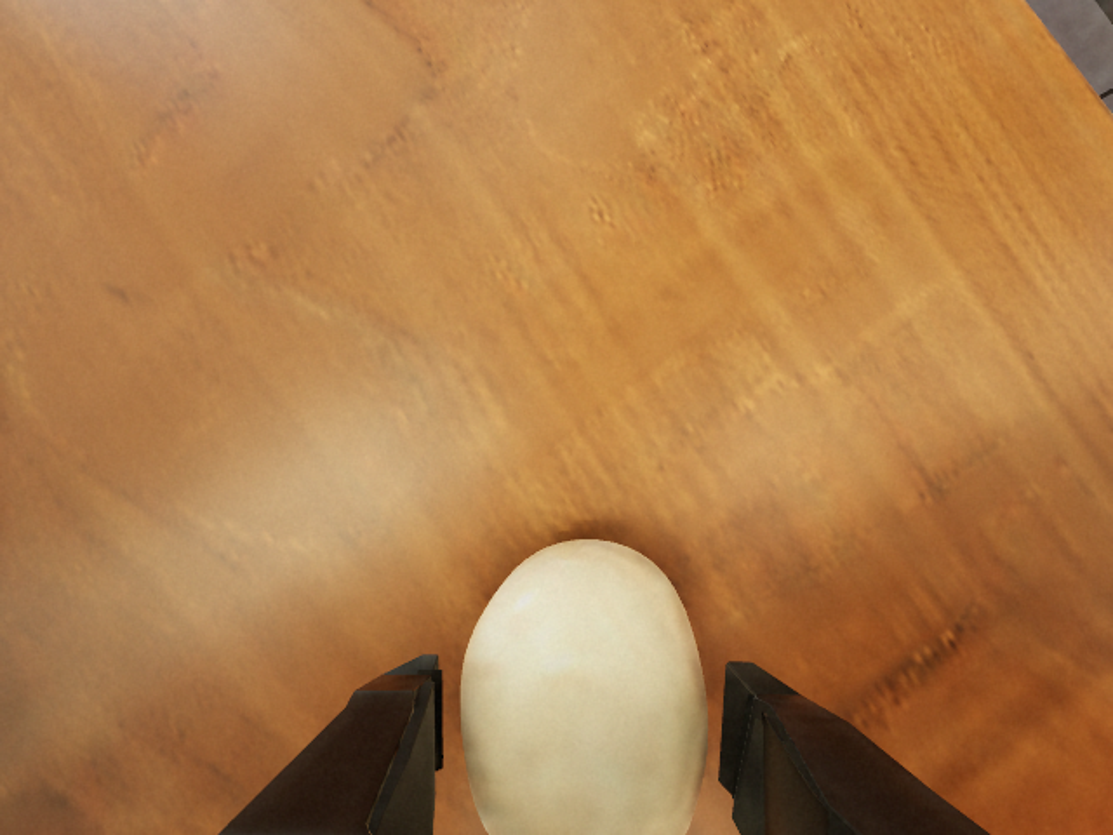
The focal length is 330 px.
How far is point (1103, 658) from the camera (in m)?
0.08
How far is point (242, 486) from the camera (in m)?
0.08
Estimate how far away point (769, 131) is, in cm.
8.2
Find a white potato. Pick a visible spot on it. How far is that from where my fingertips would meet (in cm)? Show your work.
Where the fingertips would meet: pixel (583, 695), depth ~ 6.3 cm
White potato: pixel (614, 745), depth ~ 4.8 cm
Ahead = object depth - fingertip depth = 4.8 - 6.3 = -1.5 cm
Right of the fingertips ~ 0.3 cm
Down from the fingertips ~ -0.5 cm
Total distance = sqrt(ahead**2 + right**2 + down**2) = sqrt((-1.5)**2 + 0.3**2 + (-0.5)**2) = 1.6 cm
